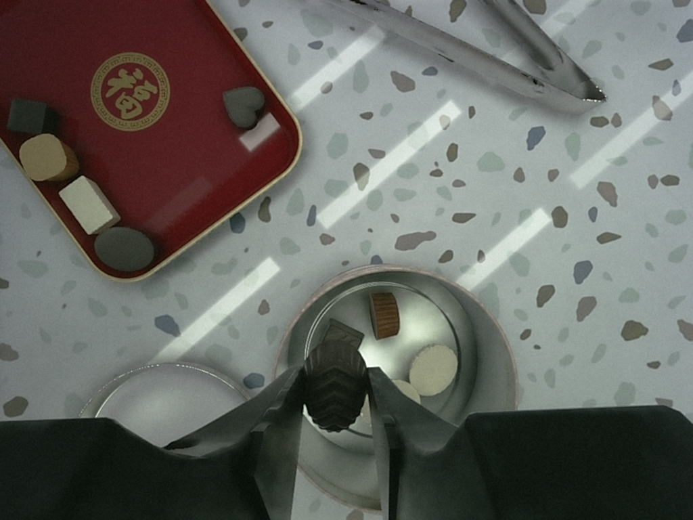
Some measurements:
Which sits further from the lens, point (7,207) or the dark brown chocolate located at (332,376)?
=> point (7,207)
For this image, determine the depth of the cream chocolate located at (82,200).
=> 24.0 cm
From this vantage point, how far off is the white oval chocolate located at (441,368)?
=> 23.2 cm
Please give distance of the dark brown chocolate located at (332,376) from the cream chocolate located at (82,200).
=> 22.0 cm
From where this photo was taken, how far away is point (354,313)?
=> 24.9 cm
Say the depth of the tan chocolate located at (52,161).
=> 23.1 cm
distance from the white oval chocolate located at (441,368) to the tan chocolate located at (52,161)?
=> 28.7 cm
